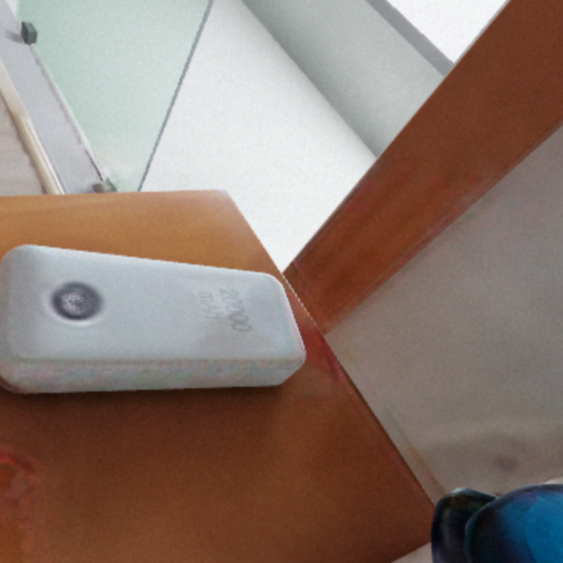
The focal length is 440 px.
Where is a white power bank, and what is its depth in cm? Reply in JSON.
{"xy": [87, 341], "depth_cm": 19.3}
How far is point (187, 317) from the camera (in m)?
0.226
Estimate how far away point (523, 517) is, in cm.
7.1
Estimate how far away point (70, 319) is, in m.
0.195
